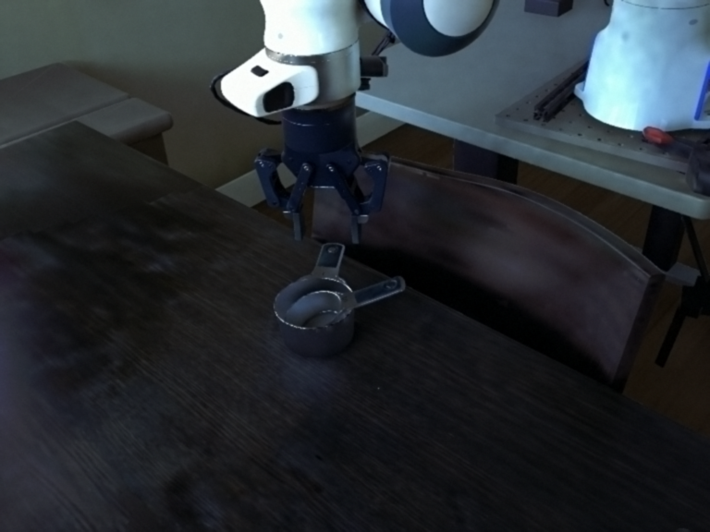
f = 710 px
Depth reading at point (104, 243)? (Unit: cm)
95.1

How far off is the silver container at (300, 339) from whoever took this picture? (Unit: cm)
73.2

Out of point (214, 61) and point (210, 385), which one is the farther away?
point (214, 61)

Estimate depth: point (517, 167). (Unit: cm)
105.5

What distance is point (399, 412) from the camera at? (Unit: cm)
68.1

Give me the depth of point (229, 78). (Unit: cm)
65.7

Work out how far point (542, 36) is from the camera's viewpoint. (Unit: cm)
120.8

